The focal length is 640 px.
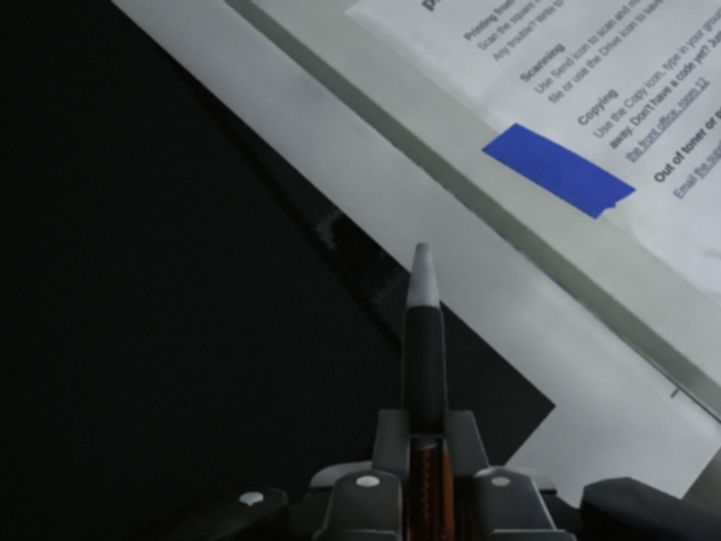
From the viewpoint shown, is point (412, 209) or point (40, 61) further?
point (40, 61)

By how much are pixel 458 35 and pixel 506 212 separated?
0.098 m

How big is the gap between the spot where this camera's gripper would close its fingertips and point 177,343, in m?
0.125

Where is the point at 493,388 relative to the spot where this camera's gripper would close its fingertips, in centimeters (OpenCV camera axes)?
(3.3, 0.0, 7.9)

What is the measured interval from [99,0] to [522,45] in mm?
202

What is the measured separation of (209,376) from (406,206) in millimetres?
102

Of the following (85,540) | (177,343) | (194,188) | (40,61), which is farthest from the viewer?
(40,61)

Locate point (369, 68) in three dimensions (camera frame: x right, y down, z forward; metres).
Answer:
(0.005, -0.098, 0.309)

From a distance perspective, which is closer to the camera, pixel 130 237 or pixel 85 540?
pixel 85 540

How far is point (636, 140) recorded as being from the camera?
28.7cm

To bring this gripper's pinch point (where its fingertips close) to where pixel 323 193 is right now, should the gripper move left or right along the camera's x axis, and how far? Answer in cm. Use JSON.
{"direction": "left", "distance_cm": 3.1}

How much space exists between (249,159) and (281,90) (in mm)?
38

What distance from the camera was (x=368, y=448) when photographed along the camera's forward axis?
22.7 cm

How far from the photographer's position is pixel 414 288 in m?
0.164

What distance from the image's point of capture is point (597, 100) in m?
0.296

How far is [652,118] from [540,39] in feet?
0.221

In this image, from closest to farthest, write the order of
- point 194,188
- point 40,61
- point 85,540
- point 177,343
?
point 85,540, point 177,343, point 194,188, point 40,61

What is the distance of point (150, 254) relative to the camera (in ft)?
0.851

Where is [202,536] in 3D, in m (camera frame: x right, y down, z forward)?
(-0.022, 0.038, 0.093)

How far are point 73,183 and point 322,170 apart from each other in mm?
103

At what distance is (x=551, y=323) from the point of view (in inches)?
9.52

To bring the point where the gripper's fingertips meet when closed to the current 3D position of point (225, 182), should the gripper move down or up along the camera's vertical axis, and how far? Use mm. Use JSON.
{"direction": "up", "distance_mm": 80}

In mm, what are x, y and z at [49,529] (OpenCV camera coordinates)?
(-104, 87, 223)

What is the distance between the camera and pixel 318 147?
0.905 ft

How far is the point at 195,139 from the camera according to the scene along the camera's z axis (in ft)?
0.914

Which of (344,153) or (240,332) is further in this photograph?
(344,153)

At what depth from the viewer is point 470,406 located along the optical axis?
9.09 inches
